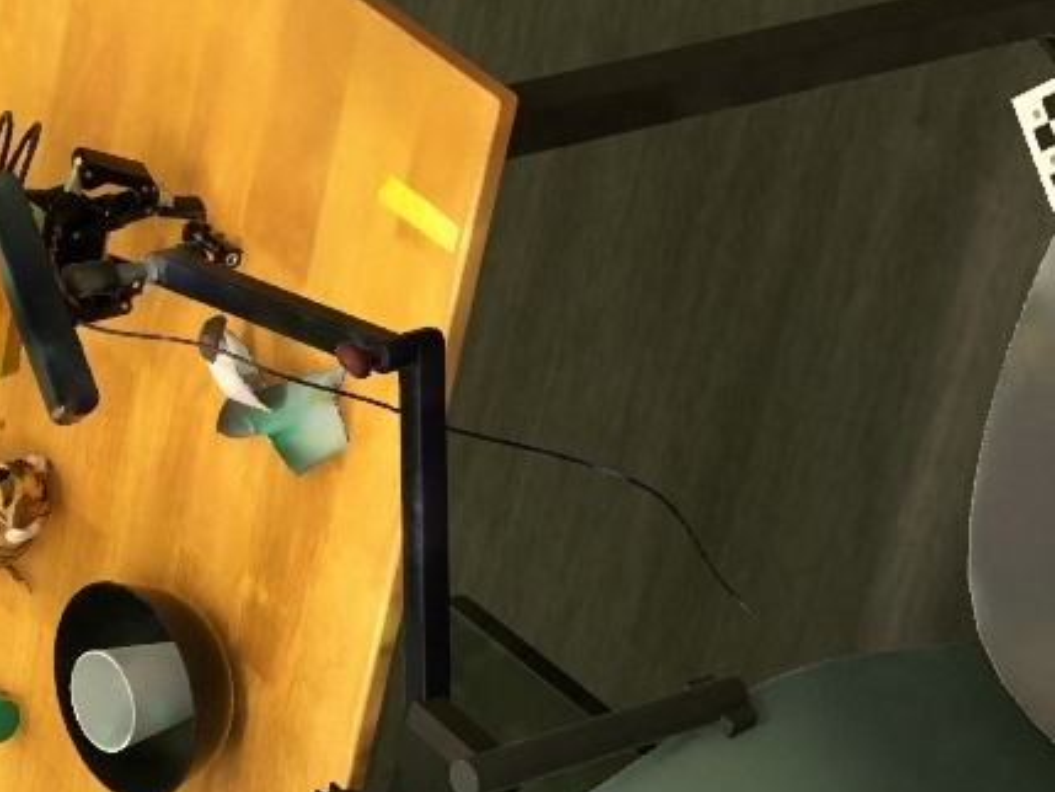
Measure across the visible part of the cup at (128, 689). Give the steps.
True size: about 7.0 cm
Endpoints: (115, 648), (145, 737)
Apparent size = sqrt((145 - 115)^2 + (737 - 648)^2) = 94 px
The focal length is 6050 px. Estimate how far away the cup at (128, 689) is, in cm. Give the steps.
Distance from the camera = focal length * true size / apparent size = 6050 * 7.0 / 94 = 450.5 cm
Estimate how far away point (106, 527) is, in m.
4.609
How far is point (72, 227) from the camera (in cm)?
437.7
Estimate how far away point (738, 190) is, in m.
5.087
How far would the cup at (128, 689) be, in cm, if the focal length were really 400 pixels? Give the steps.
Distance from the camera = focal length * true size / apparent size = 400 * 7.0 / 94 = 29.8 cm
